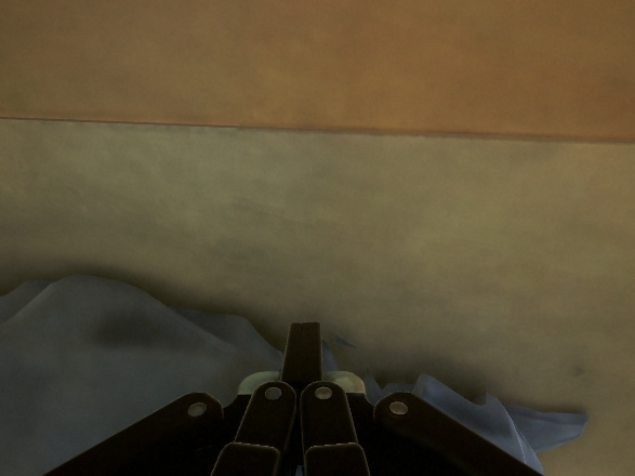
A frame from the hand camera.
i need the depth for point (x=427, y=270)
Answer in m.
0.155

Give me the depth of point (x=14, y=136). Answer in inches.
5.8

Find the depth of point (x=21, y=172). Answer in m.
0.153

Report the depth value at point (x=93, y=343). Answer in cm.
14.9

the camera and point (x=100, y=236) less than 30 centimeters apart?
yes

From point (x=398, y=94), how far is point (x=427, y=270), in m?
0.065

